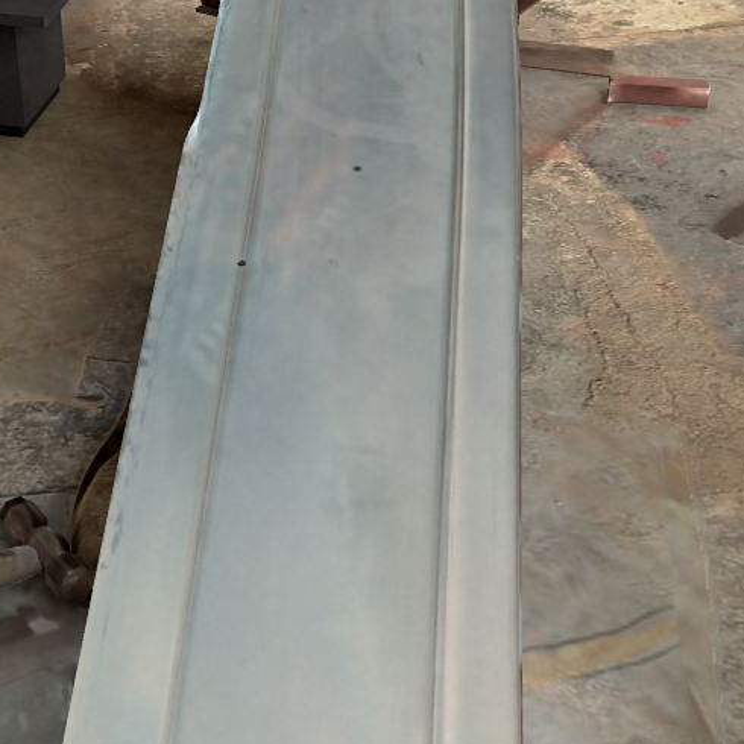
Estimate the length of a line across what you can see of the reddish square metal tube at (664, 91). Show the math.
Physical size ≈ 10.7 cm
Edge pixels: (608, 88), (709, 94)
Size in the image = √((709 - 608)² + (94 - 88)²) = 101 px
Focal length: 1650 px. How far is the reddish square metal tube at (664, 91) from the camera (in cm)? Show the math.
Depth = focal length × physical size / size in the image = 1650 × 10.7 / 101 = 174.8 cm
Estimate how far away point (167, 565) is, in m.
0.994
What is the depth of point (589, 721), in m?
1.088
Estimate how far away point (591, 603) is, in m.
1.180
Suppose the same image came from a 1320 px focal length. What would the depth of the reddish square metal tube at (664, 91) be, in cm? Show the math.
Depth = focal length × physical size / size in the image = 1320 × 10.7 / 101 = 139.8 cm
